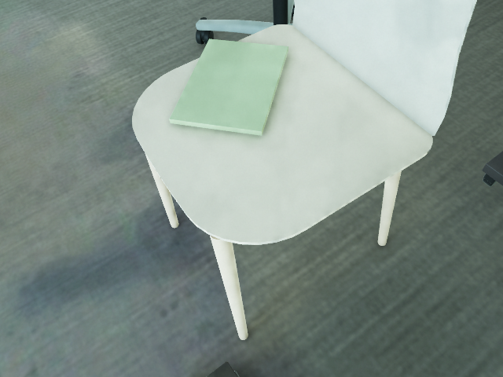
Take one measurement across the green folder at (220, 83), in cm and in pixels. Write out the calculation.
True span ≈ 17.2 cm
Opposite edges: (188, 79), (275, 91)
Span in pixels = √((275 - 188)² + (91 - 79)²) = 88 px
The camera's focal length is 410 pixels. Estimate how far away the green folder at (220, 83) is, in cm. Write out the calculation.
Depth = focal length × true span / span in pixels = 410 × 17.2 / 88 = 80.1 cm
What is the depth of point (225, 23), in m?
1.43
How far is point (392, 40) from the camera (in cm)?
69.0
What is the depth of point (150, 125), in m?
0.75
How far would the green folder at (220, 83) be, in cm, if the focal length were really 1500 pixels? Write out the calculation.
Depth = focal length × true span / span in pixels = 1500 × 17.2 / 88 = 293.2 cm
